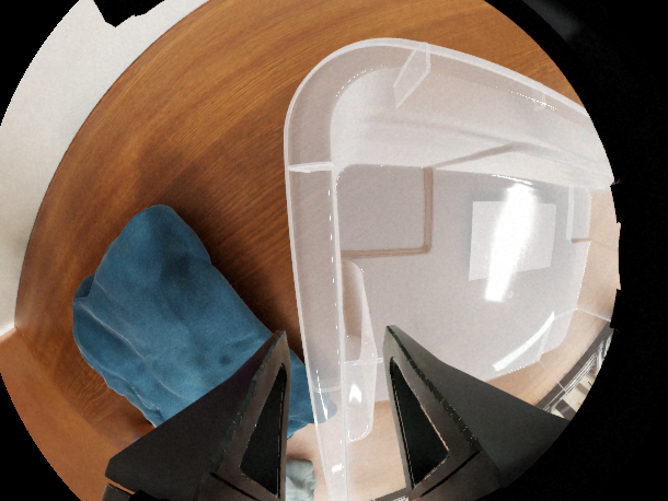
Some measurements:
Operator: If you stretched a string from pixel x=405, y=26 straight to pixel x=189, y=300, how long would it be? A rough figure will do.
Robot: It comes to 28 centimeters.
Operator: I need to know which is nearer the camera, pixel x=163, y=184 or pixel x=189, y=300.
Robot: Pretty sure it's pixel x=189, y=300.
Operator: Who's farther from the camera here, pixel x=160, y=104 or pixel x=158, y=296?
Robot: Farther: pixel x=160, y=104
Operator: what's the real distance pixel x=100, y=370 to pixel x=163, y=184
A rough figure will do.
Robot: 18 centimeters or so.
